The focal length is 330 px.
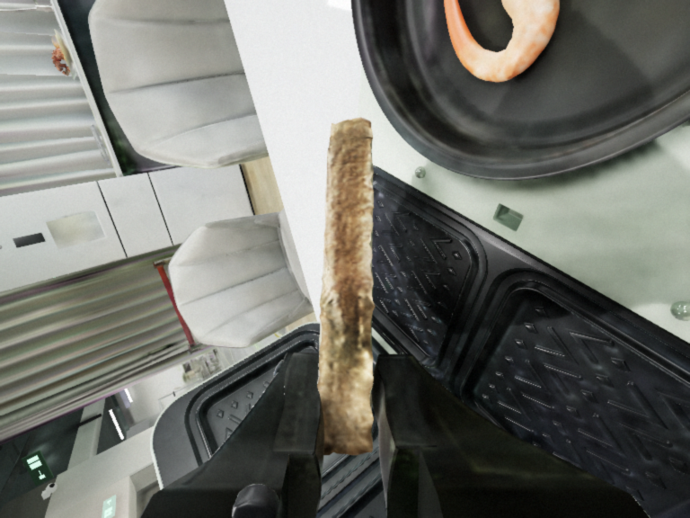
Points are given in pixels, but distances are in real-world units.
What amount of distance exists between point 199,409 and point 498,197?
0.257 metres

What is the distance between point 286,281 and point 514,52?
1.286m

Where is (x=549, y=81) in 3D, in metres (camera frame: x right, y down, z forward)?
(0.081, -0.071, 0.131)

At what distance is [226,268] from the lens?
1309 mm

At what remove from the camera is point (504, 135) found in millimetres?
151

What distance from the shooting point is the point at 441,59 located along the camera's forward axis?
0.545 feet

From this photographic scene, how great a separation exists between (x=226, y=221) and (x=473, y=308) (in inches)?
45.92

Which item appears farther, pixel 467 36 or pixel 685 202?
pixel 467 36

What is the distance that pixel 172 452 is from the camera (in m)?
0.234

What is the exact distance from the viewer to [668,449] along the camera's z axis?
13.4 cm

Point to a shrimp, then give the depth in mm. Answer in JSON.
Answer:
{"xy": [536, 36], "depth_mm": 122}

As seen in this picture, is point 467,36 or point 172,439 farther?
point 172,439

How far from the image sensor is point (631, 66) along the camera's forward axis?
0.111 metres

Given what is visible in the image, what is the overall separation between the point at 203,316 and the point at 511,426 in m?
1.279

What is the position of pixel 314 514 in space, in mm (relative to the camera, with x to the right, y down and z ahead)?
(-7, 62, 80)

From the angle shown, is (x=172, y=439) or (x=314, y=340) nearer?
(x=172, y=439)

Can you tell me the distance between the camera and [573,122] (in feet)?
0.422

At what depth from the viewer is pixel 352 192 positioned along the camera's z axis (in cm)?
11.0
